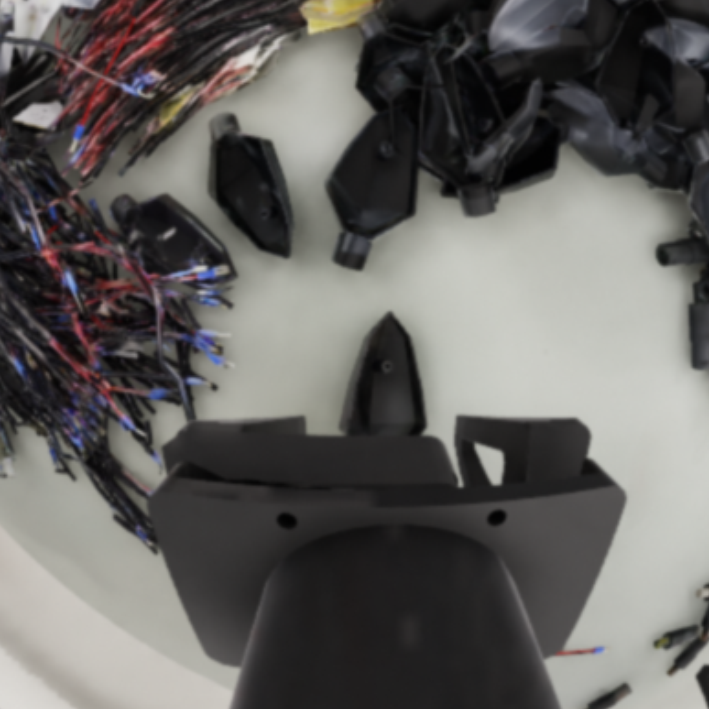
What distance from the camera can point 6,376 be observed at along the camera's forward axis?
0.702ft

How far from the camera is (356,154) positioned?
0.615 ft

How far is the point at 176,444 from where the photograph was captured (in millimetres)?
91

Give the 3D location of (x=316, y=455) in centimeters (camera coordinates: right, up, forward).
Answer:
(-0.9, -2.3, 9.0)

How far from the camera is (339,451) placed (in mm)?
91

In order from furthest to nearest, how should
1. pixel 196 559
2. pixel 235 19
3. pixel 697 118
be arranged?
pixel 235 19 → pixel 697 118 → pixel 196 559

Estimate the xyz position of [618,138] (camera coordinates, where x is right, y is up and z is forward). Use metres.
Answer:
(0.143, 0.116, 0.159)

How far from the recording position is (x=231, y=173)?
0.202 m

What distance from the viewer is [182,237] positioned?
0.208 metres

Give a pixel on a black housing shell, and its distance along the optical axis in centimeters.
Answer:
(394, 405), 21.1 centimeters

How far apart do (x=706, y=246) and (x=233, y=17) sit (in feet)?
1.098

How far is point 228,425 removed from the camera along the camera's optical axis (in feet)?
0.326

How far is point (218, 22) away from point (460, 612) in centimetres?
29.1

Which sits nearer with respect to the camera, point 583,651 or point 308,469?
point 308,469

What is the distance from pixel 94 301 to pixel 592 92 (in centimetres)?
30.7

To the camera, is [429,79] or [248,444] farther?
[429,79]

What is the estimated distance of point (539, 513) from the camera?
68mm

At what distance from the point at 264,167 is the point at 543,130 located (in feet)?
0.526
